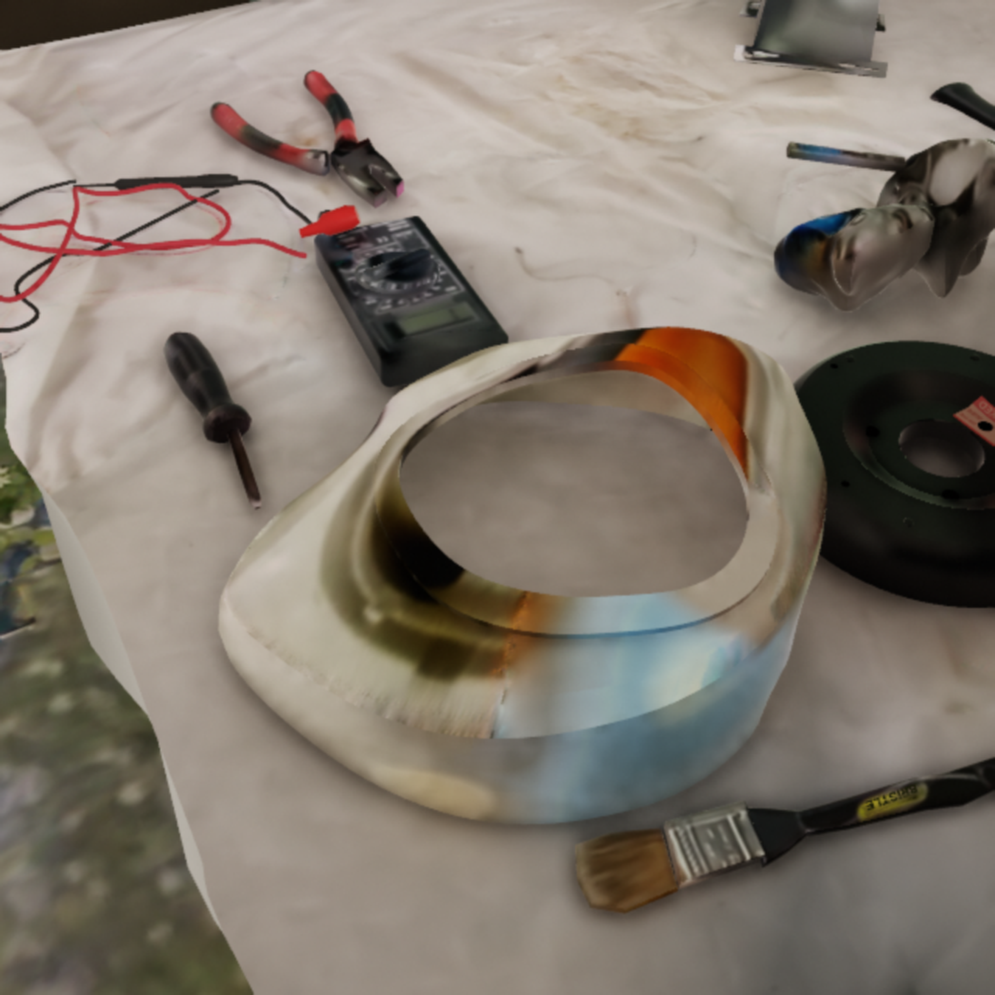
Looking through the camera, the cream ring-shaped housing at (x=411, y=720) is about 44.4 cm away.
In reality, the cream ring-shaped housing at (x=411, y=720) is 24.9 cm wide.
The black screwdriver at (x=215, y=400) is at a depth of 61.6 cm.
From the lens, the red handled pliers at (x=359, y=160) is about 78.6 cm away.
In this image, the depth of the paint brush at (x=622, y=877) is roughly 44.6 cm.
